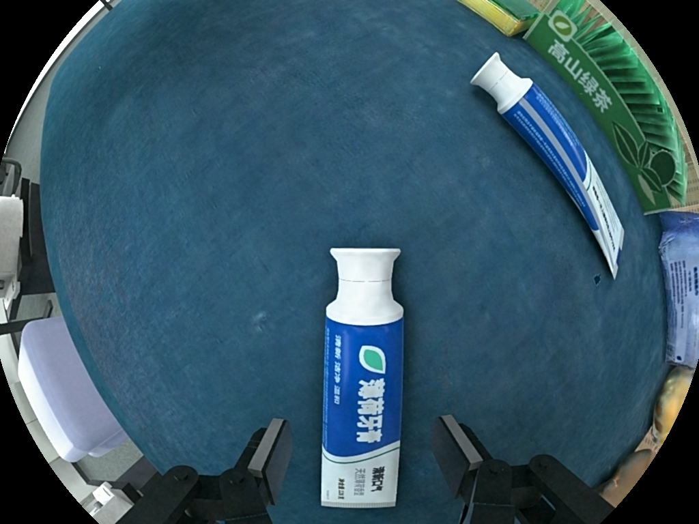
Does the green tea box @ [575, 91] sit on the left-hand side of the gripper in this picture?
nope

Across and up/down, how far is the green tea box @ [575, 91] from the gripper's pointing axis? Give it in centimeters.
22.7 centimetres to the right and 25.7 centimetres up

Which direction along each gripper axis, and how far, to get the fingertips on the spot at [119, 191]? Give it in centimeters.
19.8 centimetres to the left, 14.1 centimetres up and 4.1 centimetres forward

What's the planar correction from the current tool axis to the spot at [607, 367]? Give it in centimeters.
25.0 centimetres to the right and 2.3 centimetres down

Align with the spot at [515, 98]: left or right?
right

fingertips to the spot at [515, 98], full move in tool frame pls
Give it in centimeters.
9.8 centimetres to the right, 18.4 centimetres up and 1.1 centimetres forward

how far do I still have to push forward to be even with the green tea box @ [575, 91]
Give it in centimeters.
around 3.7 centimetres

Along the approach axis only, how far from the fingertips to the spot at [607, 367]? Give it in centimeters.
around 4.0 centimetres

